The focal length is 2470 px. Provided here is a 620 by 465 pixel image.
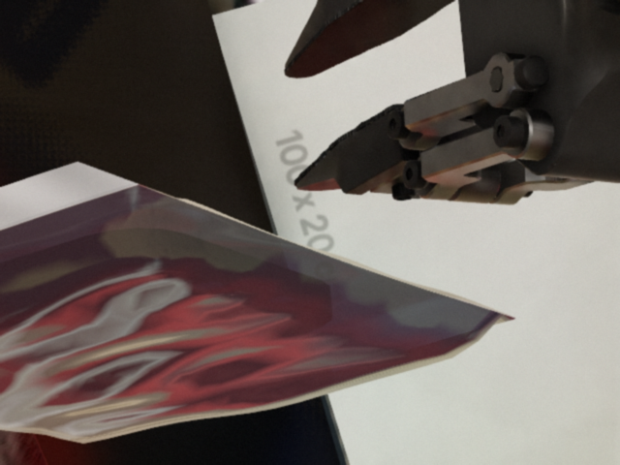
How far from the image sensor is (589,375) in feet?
3.49

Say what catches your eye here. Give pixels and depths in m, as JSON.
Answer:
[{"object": "plastic packet", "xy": [201, 337], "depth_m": 0.752}]

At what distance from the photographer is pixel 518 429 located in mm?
1069

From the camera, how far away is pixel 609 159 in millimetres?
484

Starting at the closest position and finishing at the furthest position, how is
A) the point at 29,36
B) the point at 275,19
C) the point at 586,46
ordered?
the point at 586,46
the point at 29,36
the point at 275,19

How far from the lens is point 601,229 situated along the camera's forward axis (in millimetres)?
1030

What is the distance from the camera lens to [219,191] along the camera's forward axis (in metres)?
0.94

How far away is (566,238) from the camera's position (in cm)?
102.8

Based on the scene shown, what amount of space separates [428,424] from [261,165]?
153 millimetres

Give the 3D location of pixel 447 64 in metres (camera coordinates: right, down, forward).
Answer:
(0.054, -0.066, 0.973)

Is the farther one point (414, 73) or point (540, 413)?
point (540, 413)

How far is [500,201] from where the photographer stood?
0.53 meters

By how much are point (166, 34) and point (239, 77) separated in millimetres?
71

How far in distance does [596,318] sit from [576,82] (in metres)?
0.58

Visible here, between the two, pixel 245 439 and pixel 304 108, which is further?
pixel 245 439

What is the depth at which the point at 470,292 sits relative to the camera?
3.371 feet

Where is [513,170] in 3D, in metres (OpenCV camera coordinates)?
(0.043, -0.013, 0.524)

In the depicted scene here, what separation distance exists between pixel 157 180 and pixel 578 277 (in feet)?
0.67
